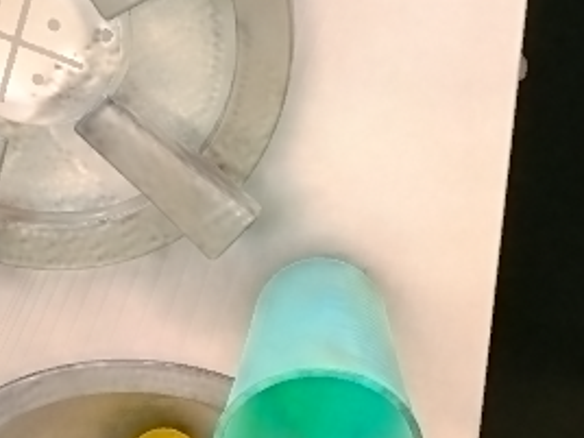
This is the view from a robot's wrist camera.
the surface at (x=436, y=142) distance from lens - 25.8 cm.
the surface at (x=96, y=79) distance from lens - 24.3 cm.
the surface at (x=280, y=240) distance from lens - 27.2 cm.
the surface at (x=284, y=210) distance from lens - 26.8 cm.
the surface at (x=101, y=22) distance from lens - 23.7 cm.
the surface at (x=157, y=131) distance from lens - 24.0 cm.
